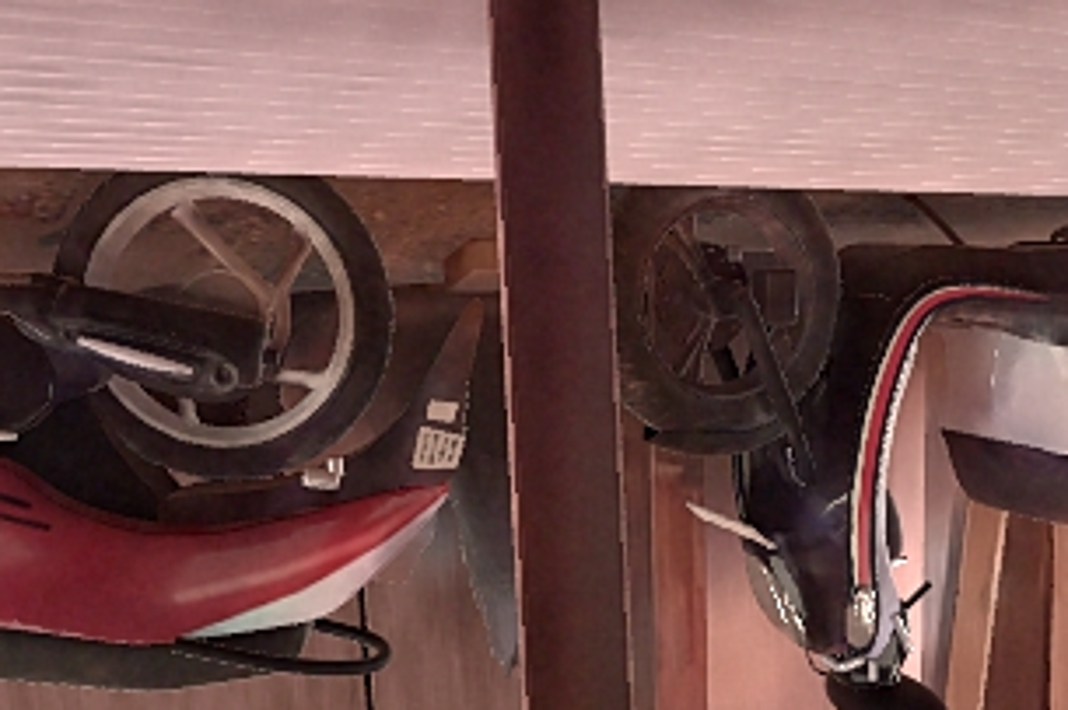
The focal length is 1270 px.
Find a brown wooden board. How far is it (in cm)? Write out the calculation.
Location: (555, 8)
Endpoints: (515, 534), (626, 528)
Apparent size = √((626 - 515)² + (534 - 528)²) = 111 px
Actual size ≈ 1.1 cm
Depth = focal length × actual size / apparent size = 1270 × 1.1 / 111 = 12.6 cm
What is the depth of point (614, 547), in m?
0.124
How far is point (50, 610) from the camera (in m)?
1.742
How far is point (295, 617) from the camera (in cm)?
184.2
